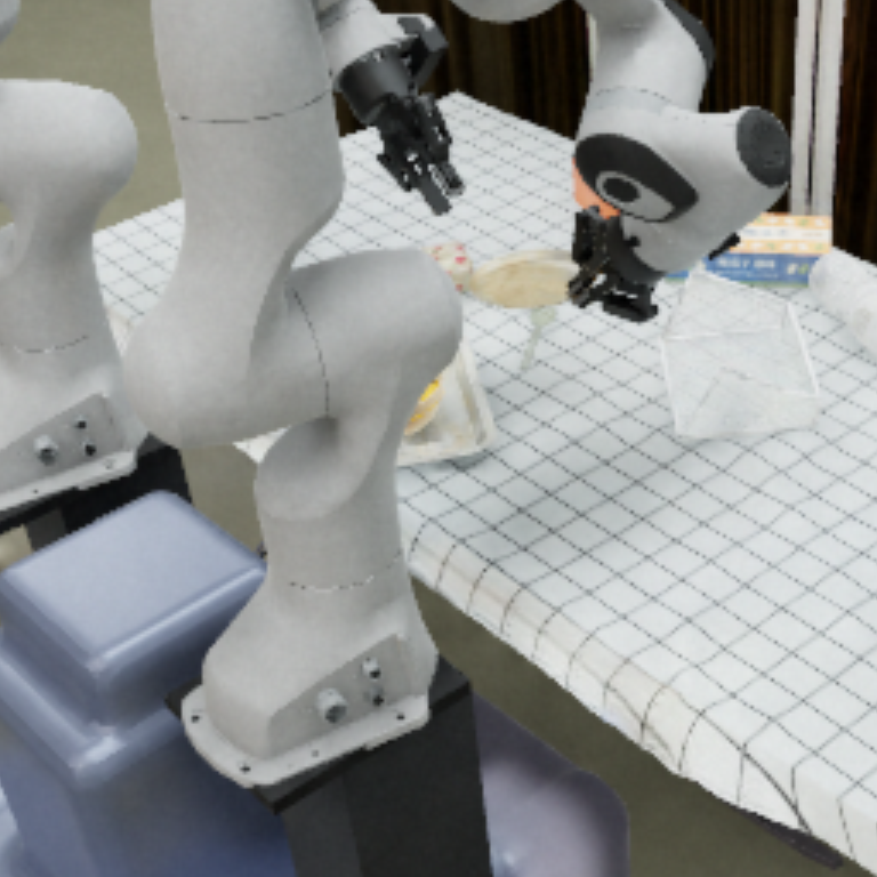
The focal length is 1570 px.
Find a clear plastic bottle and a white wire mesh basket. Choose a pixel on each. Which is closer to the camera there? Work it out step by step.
Clear plastic bottle: at (827, 282), depth ≈ 180.8 cm
White wire mesh basket: at (727, 392), depth ≈ 161.7 cm
Depths: 161.7 < 180.8
Answer: white wire mesh basket
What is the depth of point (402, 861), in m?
1.444
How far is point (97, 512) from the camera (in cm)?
164.6
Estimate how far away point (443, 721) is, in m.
1.389
